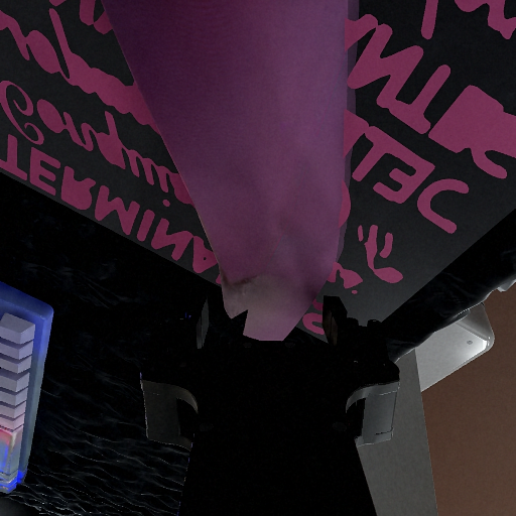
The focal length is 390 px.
Determine, in the wrist camera frame, whether the TCP must shift up or down to point straight at the point at (3, 441).
A: down B: up
A: down
Point the gripper at the point at (67, 442): going by the camera picture, up or down?
A: down B: up
A: down
Ignoring left-right and up-down, how far ahead of the fingers along the approach axis is the point at (80, 275)?
A: 4 cm B: 2 cm
A: 4 cm
